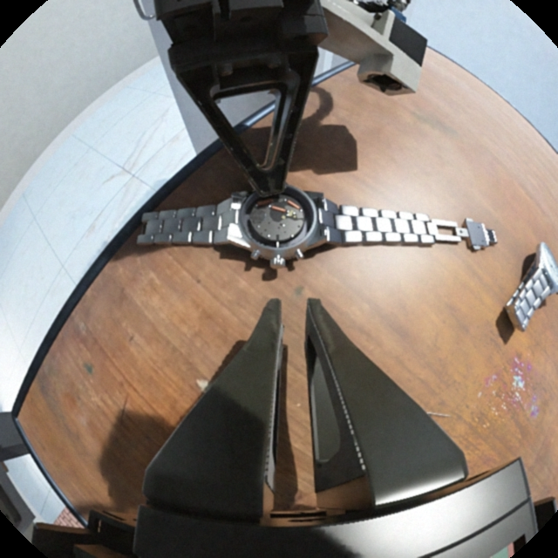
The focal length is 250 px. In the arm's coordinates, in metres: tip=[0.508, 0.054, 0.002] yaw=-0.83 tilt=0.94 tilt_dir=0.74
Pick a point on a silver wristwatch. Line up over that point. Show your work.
Silver wristwatch: at (310, 216)
Where the gripper would land: (290, 317)
Offset right in the image ≈ 0.012 m
Offset up in the image ≈ 0.053 m
Image right, in the arm's axes = (cos(yaw), sin(yaw)) = (cos(-0.83), sin(-0.83)) = (0.675, -0.738)
Image up, in the arm's axes = (-sin(yaw), cos(yaw)) = (0.738, 0.675)
Move = offset right × image right + offset up × image up = 0.012 × (0.675, -0.738) + 0.053 × (0.738, 0.675) = (0.047, 0.027) m
New position = tip + move = (0.508, 0.054) + (0.047, 0.027) = (0.555, 0.081) m
Distance to move = √(0.047² + 0.027²) = 0.054 m
Lined up before moving (within 0.02 m)? 0.054 ≥ 0.02, so no
